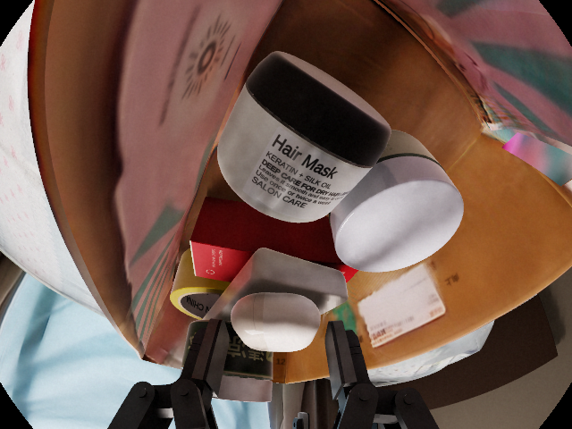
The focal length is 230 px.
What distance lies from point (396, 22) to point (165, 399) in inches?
7.30

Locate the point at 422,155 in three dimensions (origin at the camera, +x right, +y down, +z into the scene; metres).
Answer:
(0.059, -0.025, 0.084)

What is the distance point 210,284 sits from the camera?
0.478 ft

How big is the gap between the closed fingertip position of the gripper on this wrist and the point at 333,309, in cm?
9.6

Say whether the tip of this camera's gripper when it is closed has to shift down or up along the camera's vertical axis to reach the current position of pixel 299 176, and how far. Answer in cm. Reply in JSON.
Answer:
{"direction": "up", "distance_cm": 7.4}

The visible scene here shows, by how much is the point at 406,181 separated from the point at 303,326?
0.070 meters

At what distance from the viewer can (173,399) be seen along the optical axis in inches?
2.38

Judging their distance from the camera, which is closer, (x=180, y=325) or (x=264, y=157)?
(x=264, y=157)

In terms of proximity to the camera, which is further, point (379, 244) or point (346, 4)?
point (379, 244)

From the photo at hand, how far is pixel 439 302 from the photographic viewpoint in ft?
0.349

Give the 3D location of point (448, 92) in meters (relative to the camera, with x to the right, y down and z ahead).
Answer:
(0.084, -0.063, 0.085)

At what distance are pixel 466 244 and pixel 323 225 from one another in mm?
90

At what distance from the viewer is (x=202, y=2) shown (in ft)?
0.063

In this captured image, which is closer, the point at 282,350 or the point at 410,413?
the point at 410,413

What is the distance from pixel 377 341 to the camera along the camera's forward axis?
0.136 m

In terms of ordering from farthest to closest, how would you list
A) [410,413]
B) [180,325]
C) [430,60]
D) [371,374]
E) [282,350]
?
[371,374], [180,325], [282,350], [430,60], [410,413]

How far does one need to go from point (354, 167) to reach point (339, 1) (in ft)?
0.234

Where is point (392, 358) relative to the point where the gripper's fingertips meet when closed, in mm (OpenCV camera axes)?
(77, 33, 12)

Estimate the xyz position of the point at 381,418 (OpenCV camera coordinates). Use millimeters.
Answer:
(39, 84, 62)

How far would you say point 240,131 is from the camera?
0.208 ft

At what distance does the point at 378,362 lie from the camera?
0.421 feet

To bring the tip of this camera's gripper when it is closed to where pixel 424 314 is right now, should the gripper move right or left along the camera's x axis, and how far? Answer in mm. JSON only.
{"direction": "right", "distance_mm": 90}

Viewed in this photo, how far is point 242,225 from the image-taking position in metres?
0.128

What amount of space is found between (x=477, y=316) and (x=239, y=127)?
14.1 cm

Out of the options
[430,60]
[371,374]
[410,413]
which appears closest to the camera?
[410,413]

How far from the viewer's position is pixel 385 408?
6.1cm

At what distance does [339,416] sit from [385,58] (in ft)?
0.523
